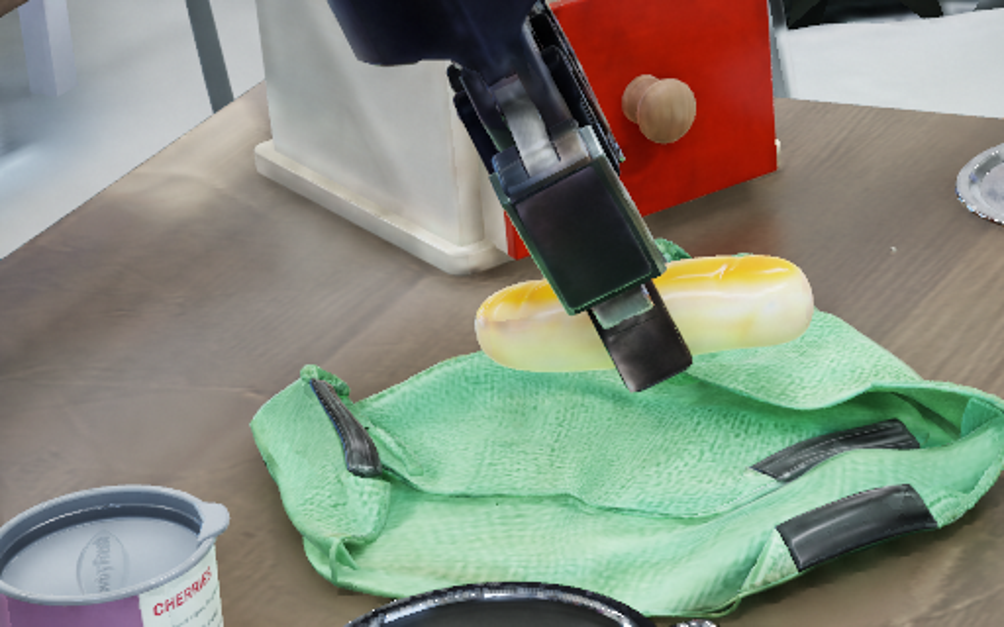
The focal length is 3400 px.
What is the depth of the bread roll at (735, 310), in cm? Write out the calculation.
Physical size ≈ 2.9 cm
Edge pixels: (729, 257), (740, 348)
Apparent size = sqrt((740 - 729)^2 + (348 - 257)^2) = 92 px
Distance = focal length * physical size / apparent size = 3400 * 2.9 / 92 = 107.2 cm
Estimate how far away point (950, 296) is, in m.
1.155
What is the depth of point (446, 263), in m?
1.208
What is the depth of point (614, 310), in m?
0.993
